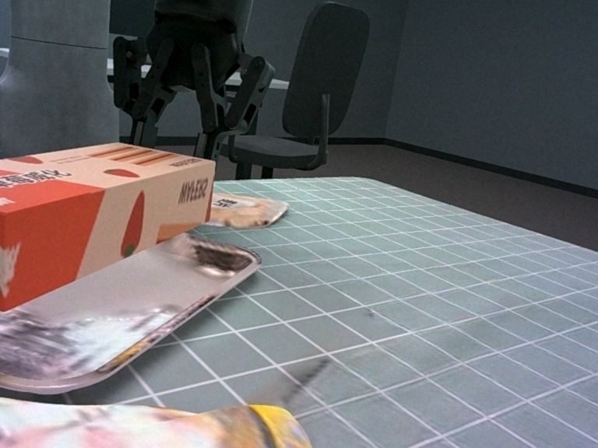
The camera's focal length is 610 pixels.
Checking: how far is the spot at [518, 263] from my camera right now?
I'd say 62.5cm.
Checking: how far is the orange red snack box seen at [93, 191] from my camera right now?
I'd say 33.2cm.
Checking: how far is the spot at [186, 338] from my camera right now?
I'd say 37.3cm.
Checking: how far is the spot at [160, 307] from my camera right now?
I'd say 40.7cm.
Checking: how far is the spot at [427, 297] from my camera right now?
I'd say 49.6cm.
Checking: how far is the spot at [406, 286] from my camera right now?
I'd say 51.4cm.
When you look at this picture and think about how far things are from the camera, which would you say is nearer, the spot at [33, 383] or the spot at [143, 189]?
The spot at [33, 383] is closer.
